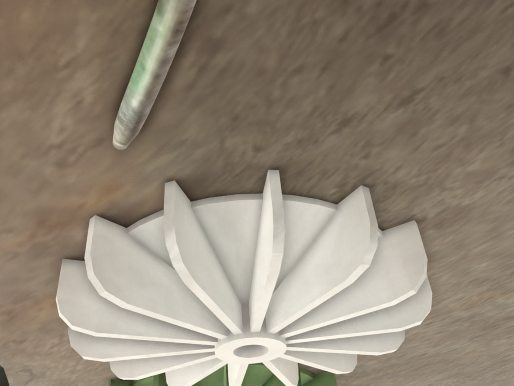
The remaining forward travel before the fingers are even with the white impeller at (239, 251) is 47 mm.
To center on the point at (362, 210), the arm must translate right.
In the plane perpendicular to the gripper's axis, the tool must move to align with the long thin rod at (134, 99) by 25 mm to the left and 47 mm up.
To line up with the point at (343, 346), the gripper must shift right.
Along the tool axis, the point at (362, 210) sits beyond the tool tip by 42 mm.
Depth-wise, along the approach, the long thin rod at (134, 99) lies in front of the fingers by 22 mm.
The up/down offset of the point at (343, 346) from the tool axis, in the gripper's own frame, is 37 mm down.
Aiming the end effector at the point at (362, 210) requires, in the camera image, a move up.
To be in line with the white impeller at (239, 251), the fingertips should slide 9 mm to the left.
